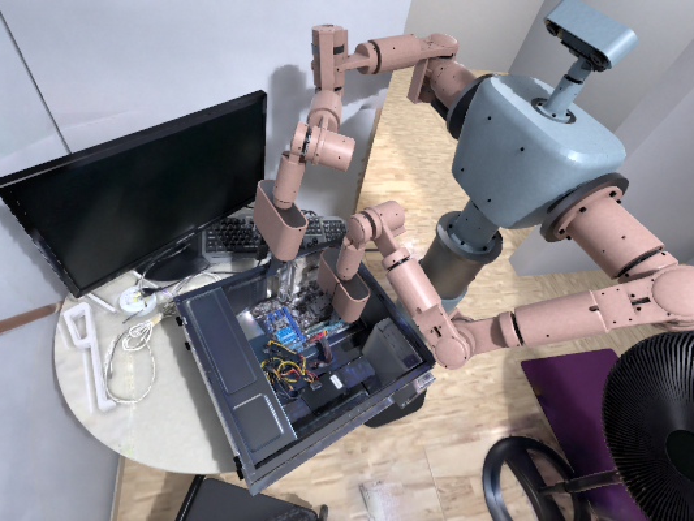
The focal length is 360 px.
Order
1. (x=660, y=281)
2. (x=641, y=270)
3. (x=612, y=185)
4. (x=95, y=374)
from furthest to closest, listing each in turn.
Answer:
(x=95, y=374) > (x=612, y=185) > (x=641, y=270) > (x=660, y=281)

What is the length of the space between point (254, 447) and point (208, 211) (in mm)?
631

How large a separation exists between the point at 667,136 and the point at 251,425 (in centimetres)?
197.2

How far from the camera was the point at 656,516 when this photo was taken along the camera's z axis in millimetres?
903

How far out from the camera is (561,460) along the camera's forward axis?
1628 mm

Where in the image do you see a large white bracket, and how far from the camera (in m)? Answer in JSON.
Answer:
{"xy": [82, 311], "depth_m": 0.879}

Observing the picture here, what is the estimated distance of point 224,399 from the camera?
651 millimetres

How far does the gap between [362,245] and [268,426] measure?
36.8 centimetres

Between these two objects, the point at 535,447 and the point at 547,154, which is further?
the point at 535,447

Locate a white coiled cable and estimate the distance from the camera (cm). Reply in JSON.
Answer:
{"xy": [150, 323], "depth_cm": 88.1}

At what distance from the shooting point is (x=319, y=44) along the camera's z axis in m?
0.726

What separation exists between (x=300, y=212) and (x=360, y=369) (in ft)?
1.422

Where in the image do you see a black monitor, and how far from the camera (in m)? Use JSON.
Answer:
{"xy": [107, 203], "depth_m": 0.738}

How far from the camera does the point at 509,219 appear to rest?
0.755 metres

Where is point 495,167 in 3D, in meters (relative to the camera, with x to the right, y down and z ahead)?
(0.304, -0.191, 0.743)

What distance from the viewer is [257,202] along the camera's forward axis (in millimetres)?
754

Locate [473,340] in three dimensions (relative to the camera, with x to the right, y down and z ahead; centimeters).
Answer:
(23.4, 14.9, 67.1)

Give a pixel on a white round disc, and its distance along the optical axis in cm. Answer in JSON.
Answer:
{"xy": [133, 304], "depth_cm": 90.0}

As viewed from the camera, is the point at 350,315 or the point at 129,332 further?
the point at 129,332

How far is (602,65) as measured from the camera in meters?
0.574

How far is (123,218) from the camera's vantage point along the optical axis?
0.791m
